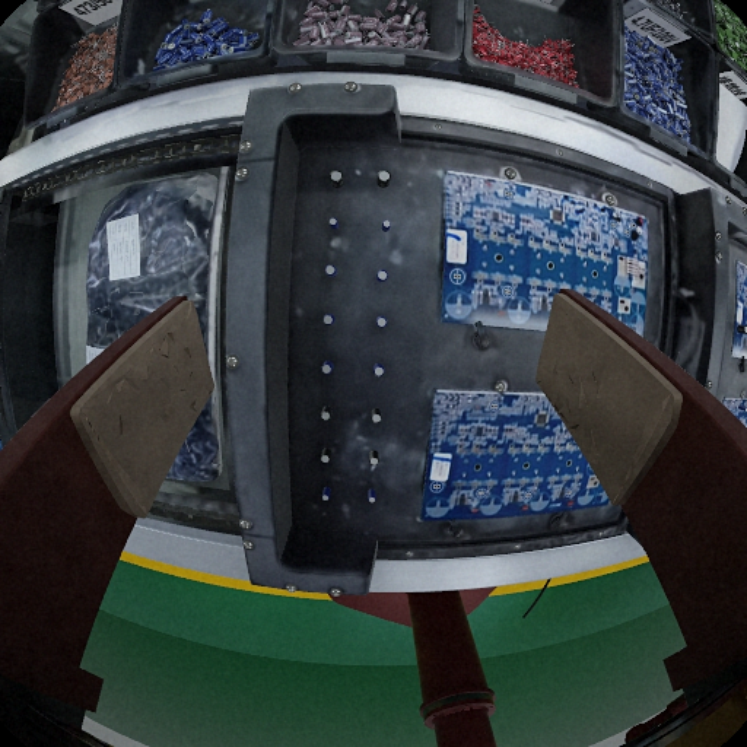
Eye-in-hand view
Q1. how much up/down does the arm need to go, in the gripper's own frame, to face the point at (571,531) straight on
[cm] Just the number. Count down as positive.
A1. 20.2

Q2. how much up/down does the arm need to go, in the gripper's own frame, to face the dark grey tray at (342,544) straight on
[cm] Just the number. Count down as positive.
A2. 18.1

Q3. how much up/down does the arm need to go, in the gripper's own frame, to face the point at (340,514) straight on
[cm] Just the number. Use signs: + is down.
A3. 17.2

